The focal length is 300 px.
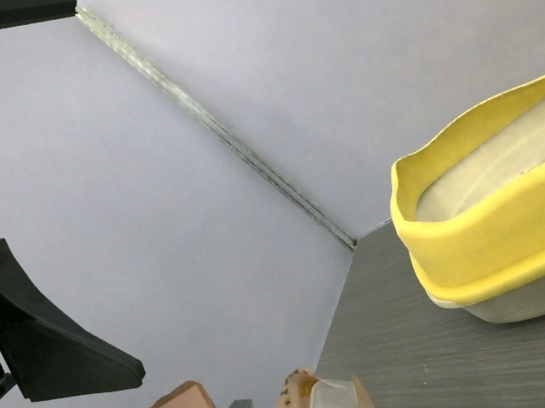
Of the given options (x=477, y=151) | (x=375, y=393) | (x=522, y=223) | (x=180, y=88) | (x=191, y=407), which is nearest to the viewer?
(x=191, y=407)

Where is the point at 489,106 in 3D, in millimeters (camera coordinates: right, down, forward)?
(317, -142, 409)

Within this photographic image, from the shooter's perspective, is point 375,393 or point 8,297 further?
point 375,393

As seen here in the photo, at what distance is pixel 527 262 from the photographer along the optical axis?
0.810 feet

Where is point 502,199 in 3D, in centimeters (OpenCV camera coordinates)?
(19.6, -0.4, 24.1)

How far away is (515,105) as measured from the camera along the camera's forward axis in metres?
0.401

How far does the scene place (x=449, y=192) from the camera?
0.485 meters

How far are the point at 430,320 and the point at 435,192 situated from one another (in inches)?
8.20

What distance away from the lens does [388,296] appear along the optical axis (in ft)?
1.729

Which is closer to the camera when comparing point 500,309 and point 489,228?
point 489,228

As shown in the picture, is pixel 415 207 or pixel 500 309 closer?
pixel 500 309

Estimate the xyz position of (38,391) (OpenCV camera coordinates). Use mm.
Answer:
(-140, 113, 194)

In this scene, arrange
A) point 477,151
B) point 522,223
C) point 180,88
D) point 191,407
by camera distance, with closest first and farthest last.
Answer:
point 191,407
point 522,223
point 477,151
point 180,88

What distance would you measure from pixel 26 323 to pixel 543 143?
605 mm

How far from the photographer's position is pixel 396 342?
440mm

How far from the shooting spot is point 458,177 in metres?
0.472

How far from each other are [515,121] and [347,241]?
0.499 metres

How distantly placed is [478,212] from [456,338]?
7.63 inches

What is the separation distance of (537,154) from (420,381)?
0.366 m

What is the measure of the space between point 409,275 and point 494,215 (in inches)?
11.78

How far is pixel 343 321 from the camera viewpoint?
59.5 cm

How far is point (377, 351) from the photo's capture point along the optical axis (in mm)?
460

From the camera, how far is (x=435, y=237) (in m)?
0.280
